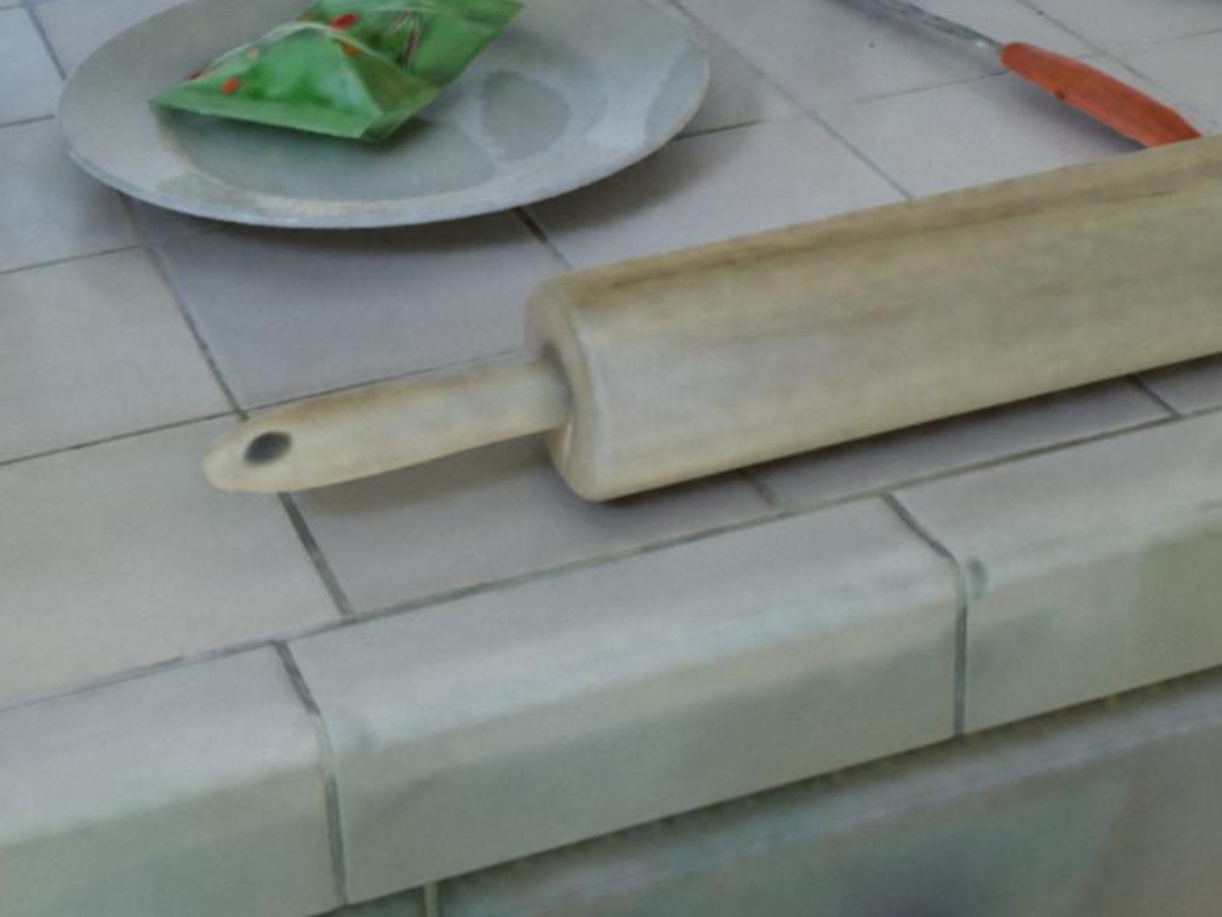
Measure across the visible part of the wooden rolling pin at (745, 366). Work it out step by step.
True size ≈ 5.5 cm
Endpoints: (719, 240), (765, 459)
Size in pixels = √((765 - 719)² + (459 - 240)²) = 224 px
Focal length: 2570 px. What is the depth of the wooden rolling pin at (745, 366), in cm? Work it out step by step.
Depth = focal length × true size / size in pixels = 2570 × 5.5 / 224 = 63.1 cm
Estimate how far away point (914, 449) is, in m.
0.656
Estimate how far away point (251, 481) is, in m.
0.611
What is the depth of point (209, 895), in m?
0.566
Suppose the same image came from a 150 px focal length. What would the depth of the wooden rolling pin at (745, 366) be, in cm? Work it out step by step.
Depth = focal length × true size / size in pixels = 150 × 5.5 / 224 = 3.7 cm
